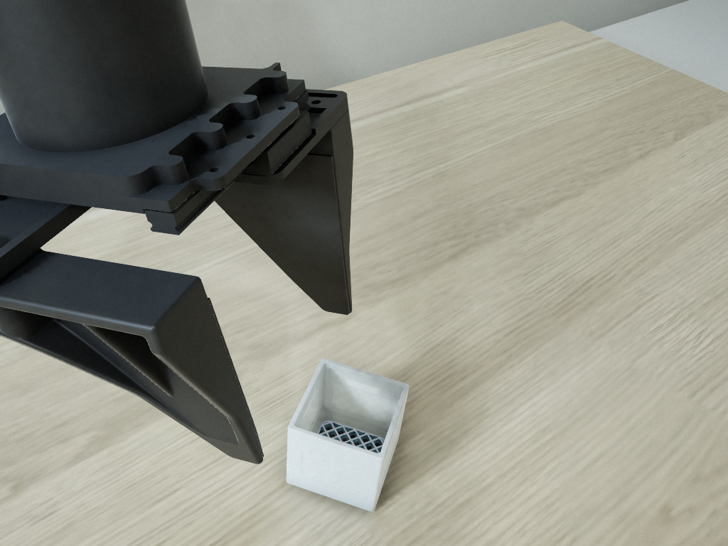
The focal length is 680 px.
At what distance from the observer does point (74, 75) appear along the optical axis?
0.17m

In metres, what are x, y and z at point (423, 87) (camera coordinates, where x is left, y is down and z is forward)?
(-0.050, -0.157, 0.577)

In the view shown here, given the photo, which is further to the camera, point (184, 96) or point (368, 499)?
point (368, 499)

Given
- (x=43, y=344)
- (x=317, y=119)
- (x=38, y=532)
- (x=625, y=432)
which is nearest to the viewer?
(x=43, y=344)

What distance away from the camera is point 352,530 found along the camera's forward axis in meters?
0.27

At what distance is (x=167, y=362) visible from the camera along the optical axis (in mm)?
166

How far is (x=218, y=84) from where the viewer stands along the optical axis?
0.21m

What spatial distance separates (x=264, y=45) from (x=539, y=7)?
1.171ft

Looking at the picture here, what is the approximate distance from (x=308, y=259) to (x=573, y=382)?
16.0 cm

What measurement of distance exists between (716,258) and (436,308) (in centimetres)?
19.5

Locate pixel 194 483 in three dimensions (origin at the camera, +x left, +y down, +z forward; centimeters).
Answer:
(7.0, 8.7, 28.2)

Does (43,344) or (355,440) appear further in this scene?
(355,440)

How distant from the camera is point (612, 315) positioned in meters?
0.38

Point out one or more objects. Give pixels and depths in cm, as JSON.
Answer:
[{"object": "white crate", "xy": [378, 414], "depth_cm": 29.9}]

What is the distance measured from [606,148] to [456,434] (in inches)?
12.22

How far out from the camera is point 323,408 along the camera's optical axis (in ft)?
1.00

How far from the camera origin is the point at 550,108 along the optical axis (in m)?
0.57

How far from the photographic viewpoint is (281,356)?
0.34 meters
